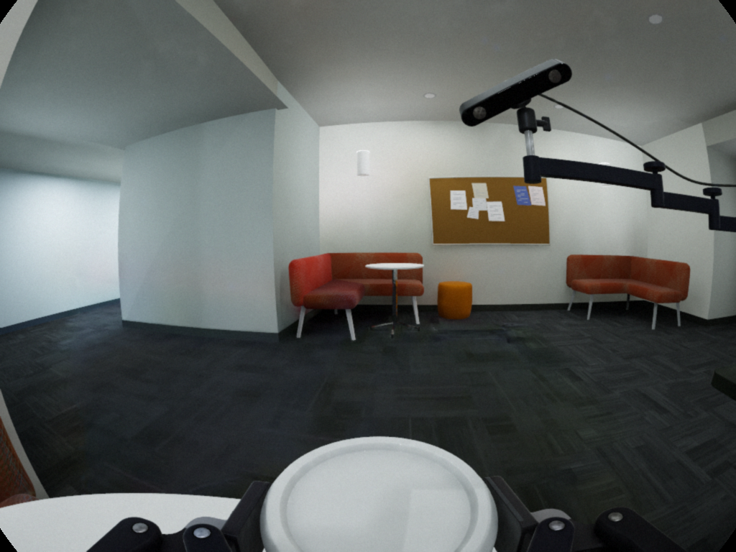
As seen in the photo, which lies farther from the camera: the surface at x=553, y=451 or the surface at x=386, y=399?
the surface at x=386, y=399

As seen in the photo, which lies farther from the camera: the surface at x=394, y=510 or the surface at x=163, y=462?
the surface at x=163, y=462

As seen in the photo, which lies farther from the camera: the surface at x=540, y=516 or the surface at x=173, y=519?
the surface at x=173, y=519

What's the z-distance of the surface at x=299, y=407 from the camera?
1679 millimeters

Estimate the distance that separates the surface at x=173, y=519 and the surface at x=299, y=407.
1640 millimeters

